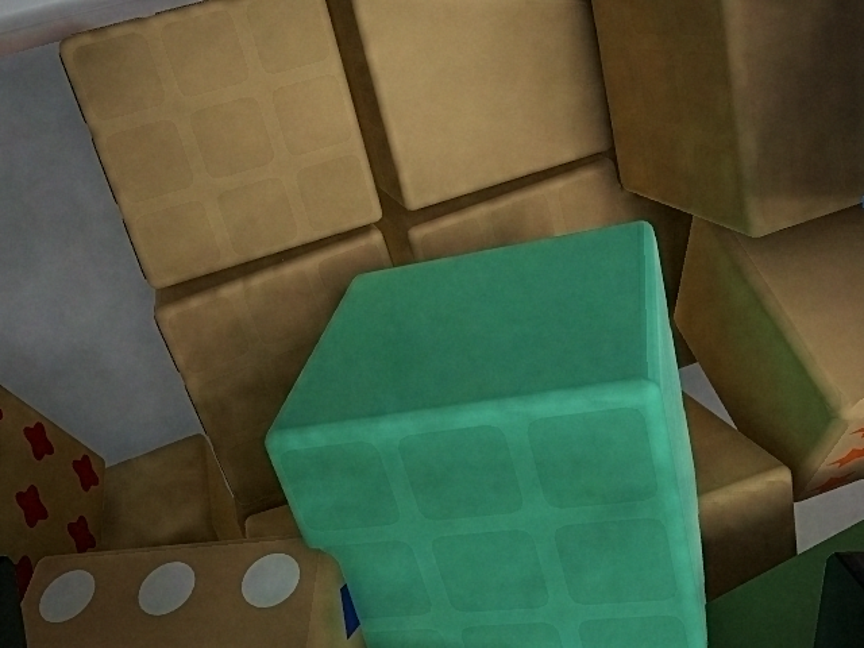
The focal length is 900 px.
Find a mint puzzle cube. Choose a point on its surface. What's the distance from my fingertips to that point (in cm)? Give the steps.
Where the fingertips would meet: pixel (421, 589), depth ≈ 9.5 cm
Mint puzzle cube: pixel (454, 467), depth ≈ 13.0 cm
Ahead = object depth - fingertip depth = 13.0 - 9.5 = 3.5 cm
Right of the fingertips ≈ 0.4 cm
Down from the fingertips ≈ -0.7 cm
Total distance = sqrt(ahead^2 + right^2 + down^2) = sqrt(3.5^2 + 0.4^2 + (-0.7)^2) = 3.6 cm
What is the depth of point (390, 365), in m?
0.14
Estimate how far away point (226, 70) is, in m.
0.18
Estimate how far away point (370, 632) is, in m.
0.15
